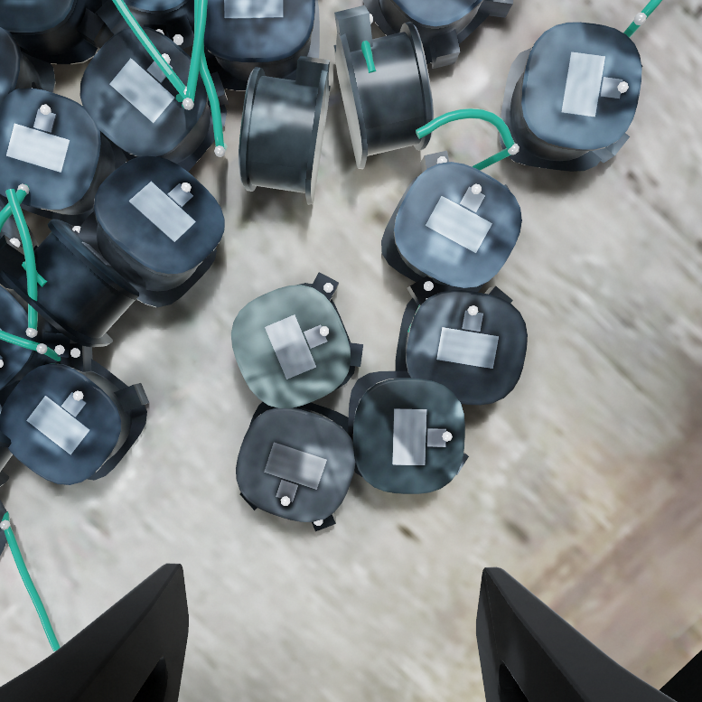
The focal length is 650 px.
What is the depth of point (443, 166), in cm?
18.5
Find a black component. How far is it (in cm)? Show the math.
Location: (429, 342)
Edges: (399, 331), (525, 352)
Apparent size = √((525 - 399)² + (352 - 331)²) = 128 px
Actual size ≈ 4.0 cm
Distance from the camera = focal length · actual size / apparent size = 650 · 4.0 / 128 = 20.3 cm
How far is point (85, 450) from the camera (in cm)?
19.4
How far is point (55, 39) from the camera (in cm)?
19.6
